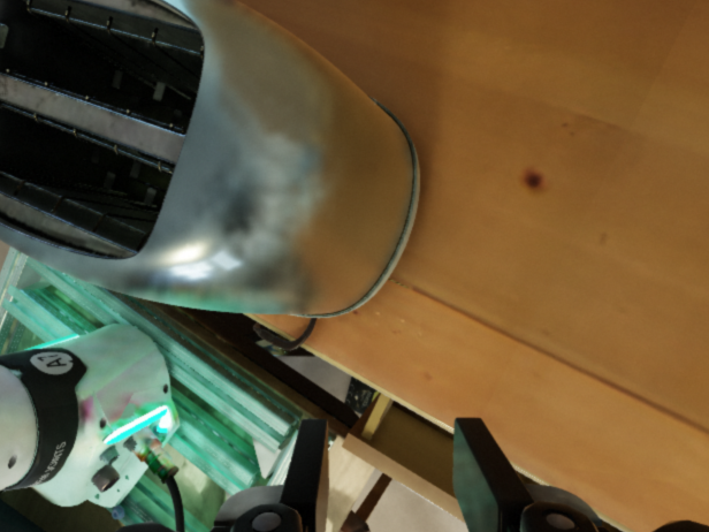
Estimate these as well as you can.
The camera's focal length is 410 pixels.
Query: What is the distance between the camera and the toaster power cord at (300,341)?
Result: 321 mm or so.
Query: What is the distance between the camera and the spot at pixel (641,227)?
Result: 271 mm or so.
Query: What is the distance between the camera and the spot at pixel (359,60)?
Result: 326 mm or so.
Query: What is the distance between the camera and the spot at pixel (508,42)?
Result: 296 mm or so.
Query: What is the distance between the camera and the spot at pixel (379,174)?
Result: 211 mm or so.
Query: What is the distance between the camera and the spot at pixel (17,236)?
Result: 172 mm or so.
